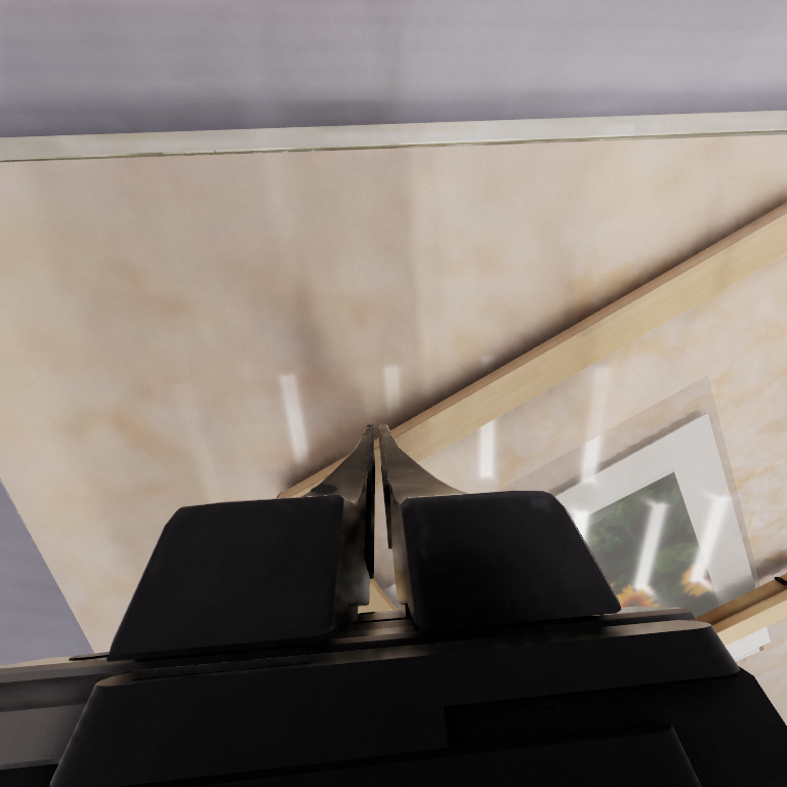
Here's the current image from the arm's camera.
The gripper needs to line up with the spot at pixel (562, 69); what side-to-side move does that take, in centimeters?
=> 11.9 cm to the right.
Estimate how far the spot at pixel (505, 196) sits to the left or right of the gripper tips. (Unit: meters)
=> 0.083 m to the right.
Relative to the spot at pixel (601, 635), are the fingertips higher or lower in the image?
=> Higher.
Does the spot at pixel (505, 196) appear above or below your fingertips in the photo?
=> Above.
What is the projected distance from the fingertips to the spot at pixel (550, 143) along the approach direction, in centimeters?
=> 12.0 cm.
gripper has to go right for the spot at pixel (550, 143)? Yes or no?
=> Yes.
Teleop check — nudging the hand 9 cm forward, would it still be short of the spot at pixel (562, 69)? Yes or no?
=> Yes.
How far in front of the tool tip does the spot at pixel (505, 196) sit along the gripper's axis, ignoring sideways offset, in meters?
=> 0.104 m.
